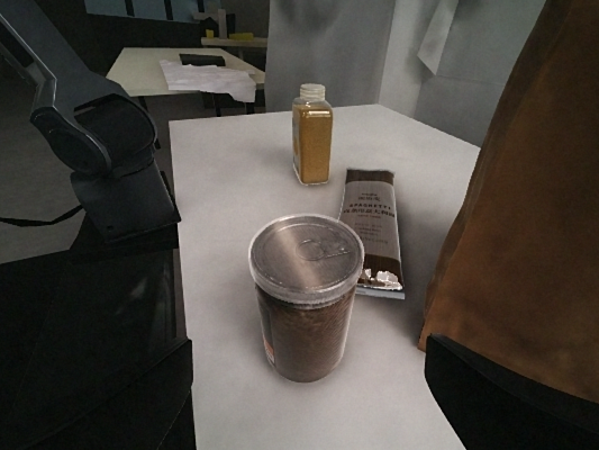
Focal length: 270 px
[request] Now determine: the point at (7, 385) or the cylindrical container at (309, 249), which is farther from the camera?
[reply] The point at (7, 385)
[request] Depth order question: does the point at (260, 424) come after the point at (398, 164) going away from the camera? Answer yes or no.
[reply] No
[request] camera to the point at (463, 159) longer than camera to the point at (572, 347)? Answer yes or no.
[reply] Yes
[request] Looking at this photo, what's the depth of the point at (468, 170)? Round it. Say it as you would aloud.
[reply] Fifty-four centimetres
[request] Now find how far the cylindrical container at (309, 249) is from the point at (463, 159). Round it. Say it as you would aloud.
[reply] Fifty-eight centimetres
